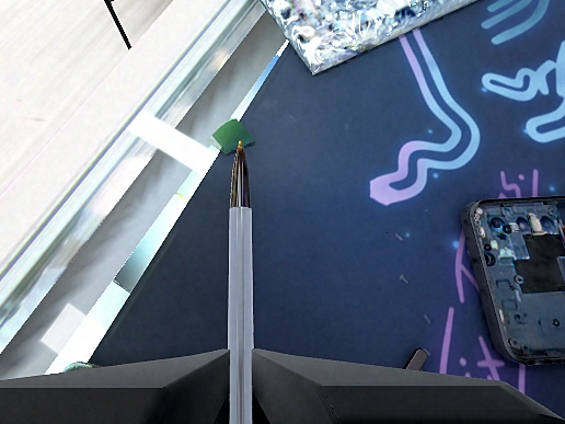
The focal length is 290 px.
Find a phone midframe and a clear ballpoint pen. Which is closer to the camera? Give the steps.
Phone midframe: at (533, 259), depth ≈ 14.6 cm
Clear ballpoint pen: at (243, 387), depth ≈ 8.3 cm
Comparison: 8.3 < 14.6
Closer: clear ballpoint pen
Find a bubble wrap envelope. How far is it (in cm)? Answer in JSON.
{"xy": [345, 14], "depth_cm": 17.9}
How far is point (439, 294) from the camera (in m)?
0.145
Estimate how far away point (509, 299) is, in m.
0.141
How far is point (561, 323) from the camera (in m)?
0.138
